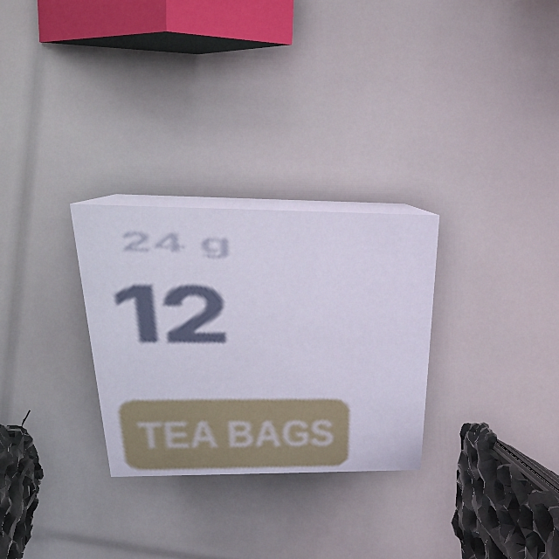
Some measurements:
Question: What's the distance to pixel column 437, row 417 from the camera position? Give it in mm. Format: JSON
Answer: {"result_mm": 122}

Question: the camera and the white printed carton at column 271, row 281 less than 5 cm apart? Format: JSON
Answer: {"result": false}

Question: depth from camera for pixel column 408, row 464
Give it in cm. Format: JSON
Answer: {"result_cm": 9.8}

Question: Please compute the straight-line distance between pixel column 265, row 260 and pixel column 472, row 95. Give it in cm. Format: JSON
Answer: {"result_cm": 5.6}

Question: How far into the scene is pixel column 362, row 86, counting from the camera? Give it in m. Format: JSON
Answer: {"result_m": 0.108}

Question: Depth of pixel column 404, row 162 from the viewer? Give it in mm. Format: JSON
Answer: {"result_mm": 111}

